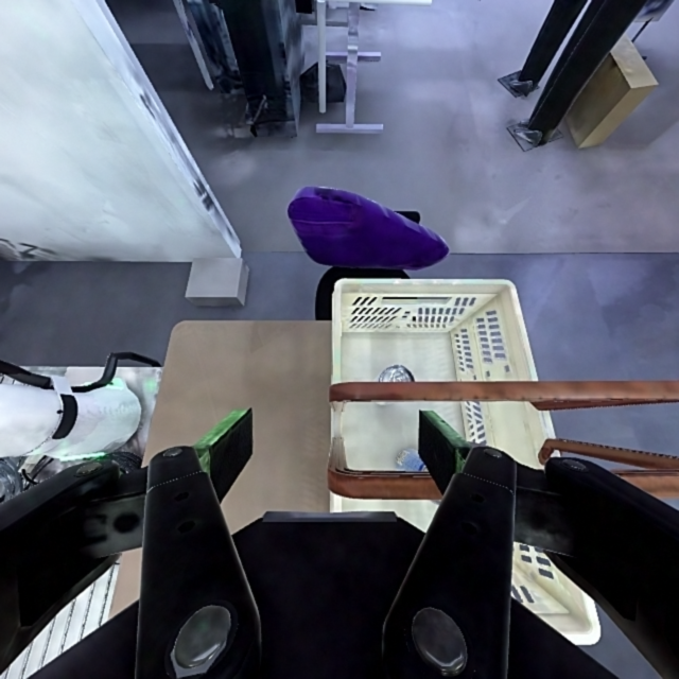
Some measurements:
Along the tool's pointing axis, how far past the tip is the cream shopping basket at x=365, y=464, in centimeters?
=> Estimated 29.5 centimeters.
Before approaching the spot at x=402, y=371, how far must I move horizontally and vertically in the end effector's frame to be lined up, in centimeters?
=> In the gripper's frame, pointing the fingers straight at the spot at x=402, y=371 calls for a shift of 9.5 centimeters to the right and 1.6 centimeters down.
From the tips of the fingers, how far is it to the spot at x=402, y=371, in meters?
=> roughly 0.246 meters
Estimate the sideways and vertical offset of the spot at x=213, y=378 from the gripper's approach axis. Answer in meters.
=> It's 0.252 meters to the left and 0.054 meters down.
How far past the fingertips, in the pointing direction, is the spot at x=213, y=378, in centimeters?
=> 35.6 centimeters ahead.
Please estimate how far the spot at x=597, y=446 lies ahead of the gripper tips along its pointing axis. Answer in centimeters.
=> 8.5 centimeters forward.
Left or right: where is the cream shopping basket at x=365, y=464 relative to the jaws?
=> Should be right.
